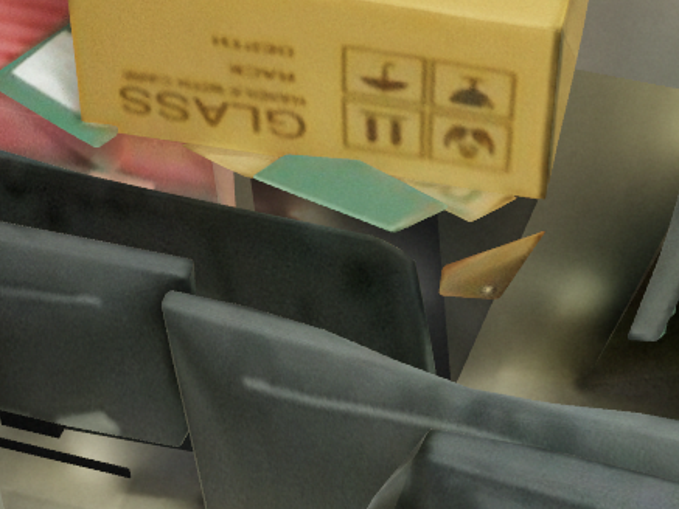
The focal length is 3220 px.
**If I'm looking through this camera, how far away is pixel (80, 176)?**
231 cm

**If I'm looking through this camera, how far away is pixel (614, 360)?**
252 cm

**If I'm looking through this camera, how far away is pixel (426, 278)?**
245 cm

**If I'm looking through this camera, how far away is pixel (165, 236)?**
233 cm

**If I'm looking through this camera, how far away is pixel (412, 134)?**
228 cm

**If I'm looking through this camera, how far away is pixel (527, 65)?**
221 cm

